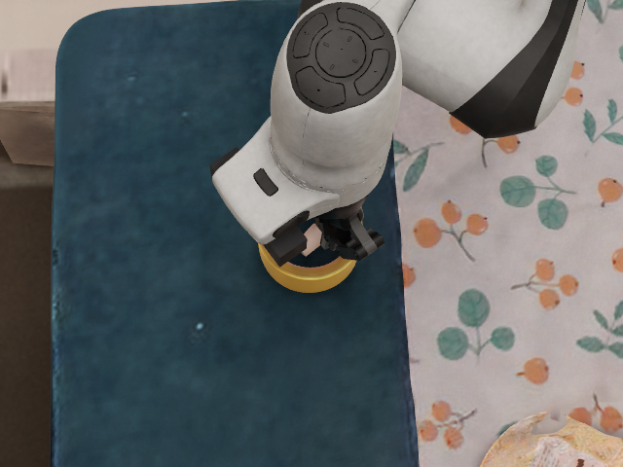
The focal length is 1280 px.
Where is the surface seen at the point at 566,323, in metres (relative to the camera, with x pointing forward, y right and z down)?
(1.203, 0.239, 0.085)

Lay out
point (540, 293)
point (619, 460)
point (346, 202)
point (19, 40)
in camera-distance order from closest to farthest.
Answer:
point (346, 202) → point (619, 460) → point (540, 293) → point (19, 40)

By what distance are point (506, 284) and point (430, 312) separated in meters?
0.08

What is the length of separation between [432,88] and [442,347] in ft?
1.27

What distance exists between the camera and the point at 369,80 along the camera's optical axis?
2.611 ft

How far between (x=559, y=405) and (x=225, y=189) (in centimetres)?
42.6

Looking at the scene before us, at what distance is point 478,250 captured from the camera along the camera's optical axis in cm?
122.3

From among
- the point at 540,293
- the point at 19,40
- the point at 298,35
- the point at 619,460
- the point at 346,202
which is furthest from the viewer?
the point at 19,40

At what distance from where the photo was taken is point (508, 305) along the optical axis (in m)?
1.21

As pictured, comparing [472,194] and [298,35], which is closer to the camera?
[298,35]

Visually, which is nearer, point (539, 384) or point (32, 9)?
point (539, 384)

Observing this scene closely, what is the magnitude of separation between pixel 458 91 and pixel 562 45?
0.243 feet

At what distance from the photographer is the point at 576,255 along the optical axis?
122.4cm

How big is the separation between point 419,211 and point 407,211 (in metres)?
0.01

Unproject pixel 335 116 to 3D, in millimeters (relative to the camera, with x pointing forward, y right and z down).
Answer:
(803, 15, -74)

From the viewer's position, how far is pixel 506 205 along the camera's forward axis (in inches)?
48.72

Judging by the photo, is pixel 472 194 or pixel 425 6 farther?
pixel 472 194

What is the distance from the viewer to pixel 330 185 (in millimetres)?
905

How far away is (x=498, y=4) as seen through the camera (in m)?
0.85

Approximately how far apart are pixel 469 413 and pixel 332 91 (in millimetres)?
476

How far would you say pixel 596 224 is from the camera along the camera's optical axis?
1.23 meters

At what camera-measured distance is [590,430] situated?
115.4cm

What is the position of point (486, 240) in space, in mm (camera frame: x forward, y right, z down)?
(1225, 167, 7)
